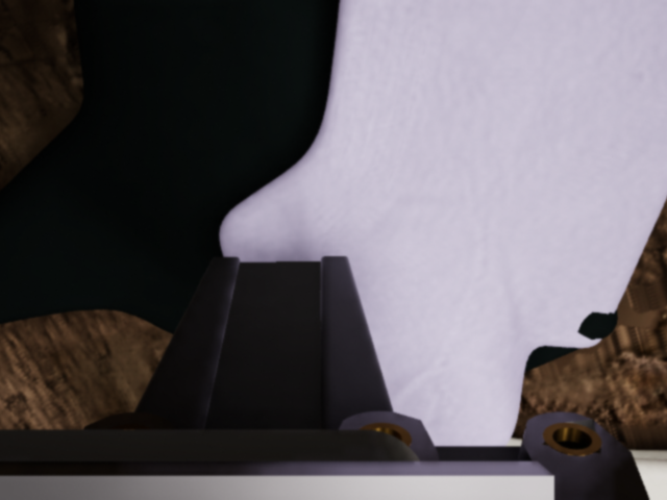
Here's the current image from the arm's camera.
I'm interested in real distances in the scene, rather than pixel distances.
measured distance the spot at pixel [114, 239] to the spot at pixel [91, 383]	4 centimeters
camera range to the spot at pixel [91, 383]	21 centimeters
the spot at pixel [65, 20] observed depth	19 centimeters
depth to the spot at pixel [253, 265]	15 centimeters
